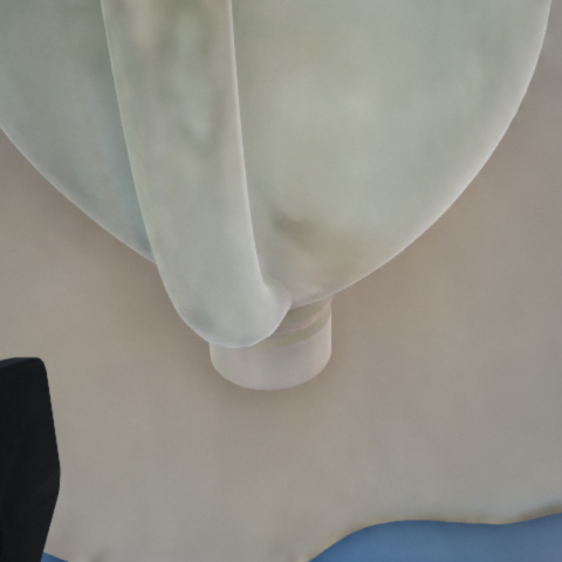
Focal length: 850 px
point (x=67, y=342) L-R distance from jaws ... 8.9 centimetres left
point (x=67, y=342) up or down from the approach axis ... down
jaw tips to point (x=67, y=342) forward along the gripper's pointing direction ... 18.0 centimetres
